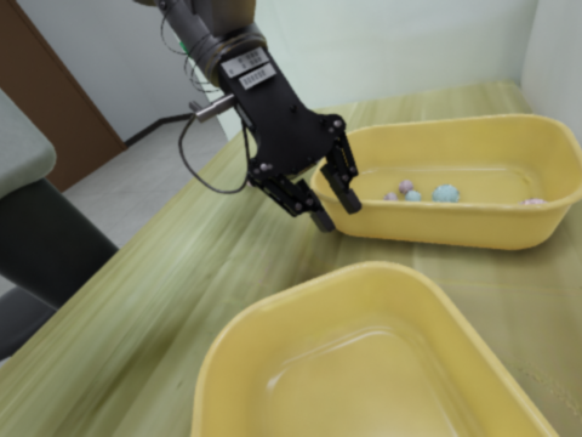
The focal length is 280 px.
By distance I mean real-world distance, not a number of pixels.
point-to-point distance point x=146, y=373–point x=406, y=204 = 289 mm
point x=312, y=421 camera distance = 196 mm
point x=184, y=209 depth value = 498 mm
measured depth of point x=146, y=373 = 277 mm
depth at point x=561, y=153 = 238 mm
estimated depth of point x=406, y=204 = 236 mm
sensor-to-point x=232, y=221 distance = 424 mm
